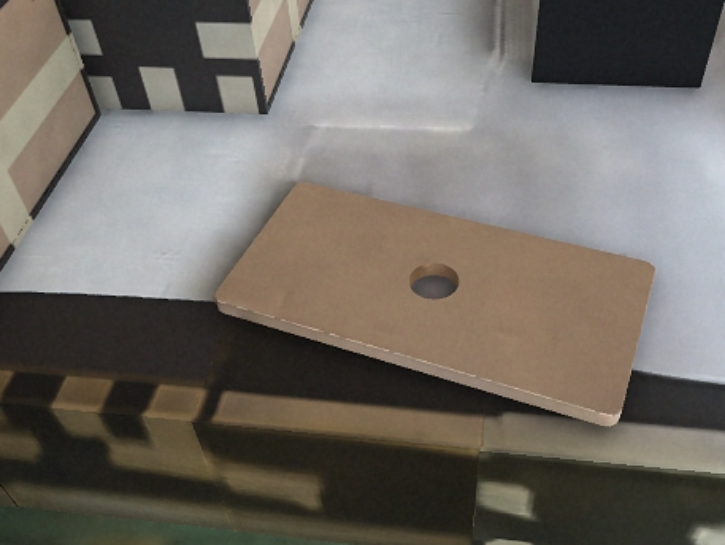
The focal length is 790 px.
**Question:** In terms of distance from the camera, does the panel at column 552, row 342 exceed the surface at column 49, row 275? (Y/N)
**Answer:** N

**Question:** Could you check which is nearer to the camera, the surface at column 49, row 161 or the surface at column 386, row 437?
**Answer:** For the surface at column 49, row 161 versus the surface at column 386, row 437, closer to the camera is the surface at column 386, row 437.

**Question:** Can you tell if the surface at column 157, row 86 is more than 200 mm away from the camera? (Y/N)
**Answer:** Y

